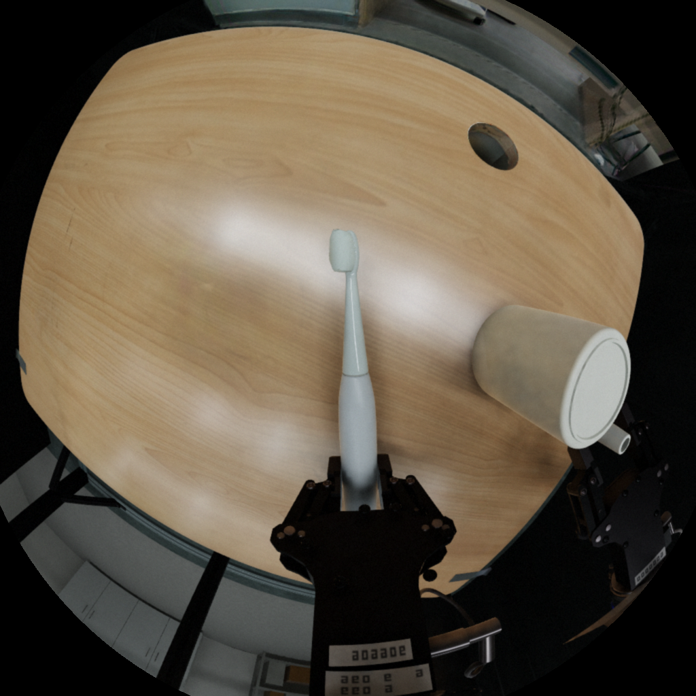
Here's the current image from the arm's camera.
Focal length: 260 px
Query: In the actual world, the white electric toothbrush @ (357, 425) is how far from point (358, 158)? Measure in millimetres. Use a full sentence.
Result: From the white electric toothbrush @ (357, 425) to point (358, 158) it is 181 millimetres.
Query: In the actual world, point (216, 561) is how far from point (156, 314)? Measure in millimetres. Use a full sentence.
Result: From point (216, 561) to point (156, 314) it is 590 millimetres.
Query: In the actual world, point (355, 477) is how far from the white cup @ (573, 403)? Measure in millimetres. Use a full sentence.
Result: From point (355, 477) to the white cup @ (573, 403) it is 130 millimetres.
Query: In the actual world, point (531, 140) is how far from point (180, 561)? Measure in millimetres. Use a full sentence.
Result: From point (531, 140) to point (180, 561) it is 2168 millimetres.
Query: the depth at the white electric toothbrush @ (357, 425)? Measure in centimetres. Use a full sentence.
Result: The white electric toothbrush @ (357, 425) is at a depth of 14.5 centimetres.
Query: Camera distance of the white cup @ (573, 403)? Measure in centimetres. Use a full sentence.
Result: The range from the camera to the white cup @ (573, 403) is 8.6 centimetres.
